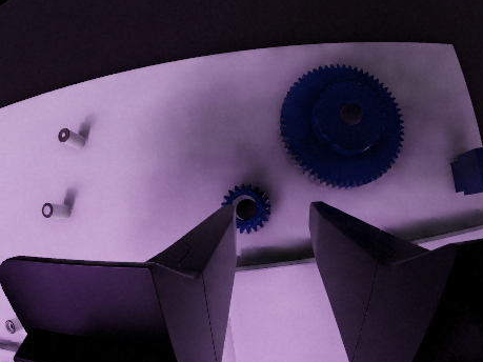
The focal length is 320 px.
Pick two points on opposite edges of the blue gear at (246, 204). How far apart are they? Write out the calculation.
Real size: about 2.2 cm
Edge pixels: (235, 186), (261, 227)
Size in the image = sqrt((261 - 235)^2 + (227 - 186)^2) = 49 px
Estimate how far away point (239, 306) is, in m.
0.130
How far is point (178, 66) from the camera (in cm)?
16.1
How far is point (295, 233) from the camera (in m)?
0.147
